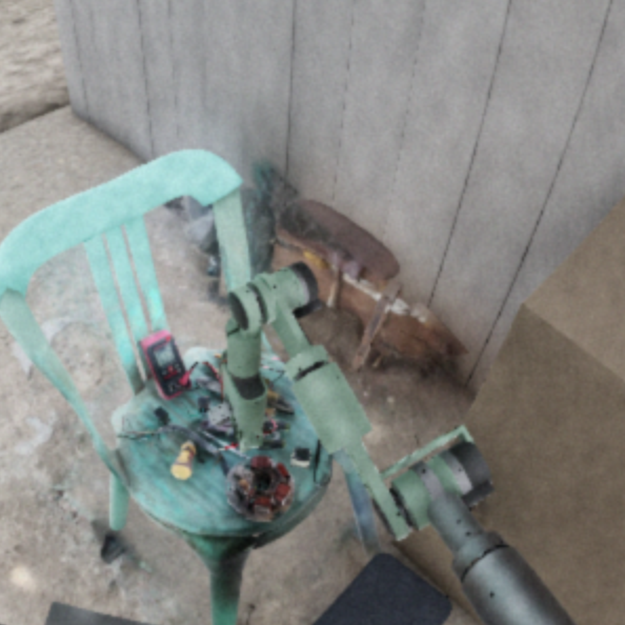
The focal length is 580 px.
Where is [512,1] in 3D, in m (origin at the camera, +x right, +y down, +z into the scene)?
(0.419, -0.625, 1.019)

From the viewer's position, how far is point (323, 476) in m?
1.00

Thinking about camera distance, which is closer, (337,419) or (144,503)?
(337,419)

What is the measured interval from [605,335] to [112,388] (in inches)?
51.86

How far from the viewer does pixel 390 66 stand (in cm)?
132.6

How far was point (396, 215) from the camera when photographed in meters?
1.56

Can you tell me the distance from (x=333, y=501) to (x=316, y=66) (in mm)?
1153

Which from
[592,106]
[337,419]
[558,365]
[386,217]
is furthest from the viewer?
[386,217]

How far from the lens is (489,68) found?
114.1cm

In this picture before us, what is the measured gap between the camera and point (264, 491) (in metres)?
0.92

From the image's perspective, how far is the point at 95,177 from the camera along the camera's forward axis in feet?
7.69

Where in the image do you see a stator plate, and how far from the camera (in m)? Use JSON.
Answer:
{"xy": [257, 499], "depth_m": 0.907}

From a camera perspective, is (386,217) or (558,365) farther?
(386,217)

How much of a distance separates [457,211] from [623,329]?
2.351 feet

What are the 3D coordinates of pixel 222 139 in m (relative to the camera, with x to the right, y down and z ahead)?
(-0.306, -0.610, 1.967)

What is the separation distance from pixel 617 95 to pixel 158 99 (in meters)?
1.71

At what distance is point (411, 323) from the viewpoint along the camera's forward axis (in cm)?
167.0

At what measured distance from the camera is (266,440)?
101.4 cm
